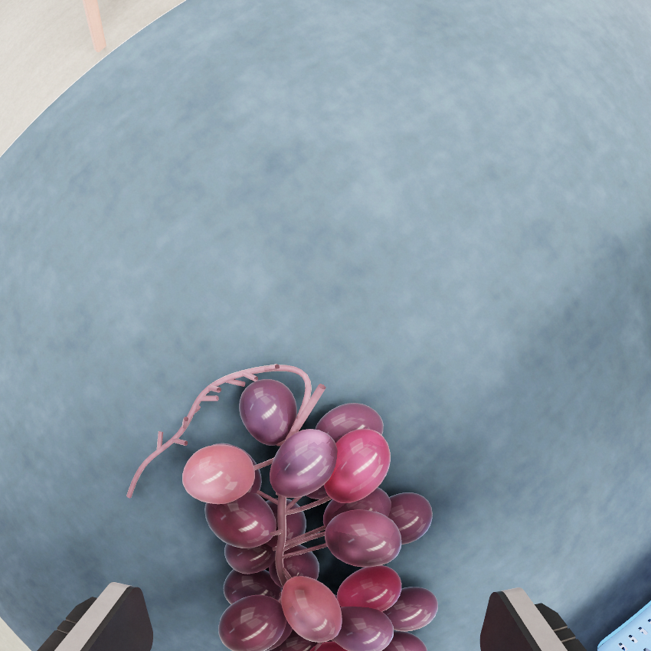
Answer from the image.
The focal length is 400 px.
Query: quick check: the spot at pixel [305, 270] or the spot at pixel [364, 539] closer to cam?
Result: spot at pixel [364, 539]
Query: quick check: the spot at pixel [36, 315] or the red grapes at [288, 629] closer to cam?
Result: red grapes at [288, 629]
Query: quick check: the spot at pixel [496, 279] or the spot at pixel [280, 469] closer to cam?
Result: spot at pixel [280, 469]
